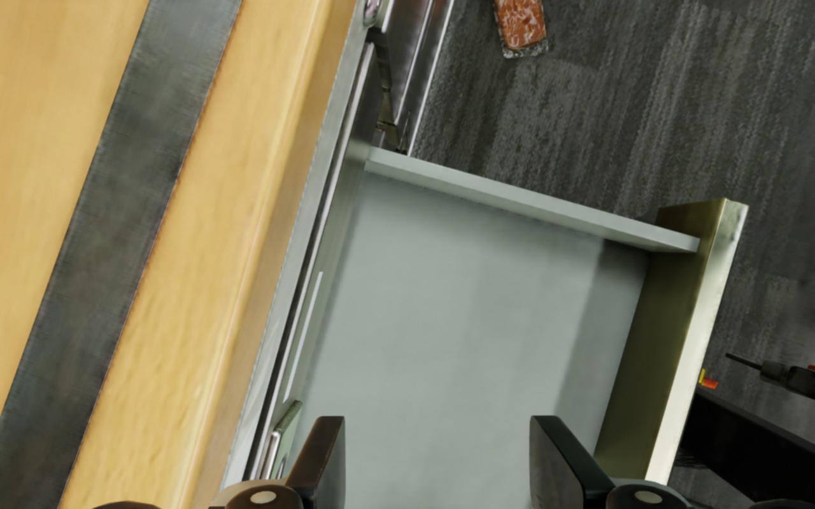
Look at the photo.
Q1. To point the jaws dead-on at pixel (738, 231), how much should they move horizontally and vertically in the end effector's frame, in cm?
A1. 20.0 right / 5.6 up

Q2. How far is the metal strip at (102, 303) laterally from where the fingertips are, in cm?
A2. 9.8 left

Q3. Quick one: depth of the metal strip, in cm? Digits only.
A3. 15.4

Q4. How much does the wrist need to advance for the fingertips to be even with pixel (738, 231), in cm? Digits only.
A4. 20.0

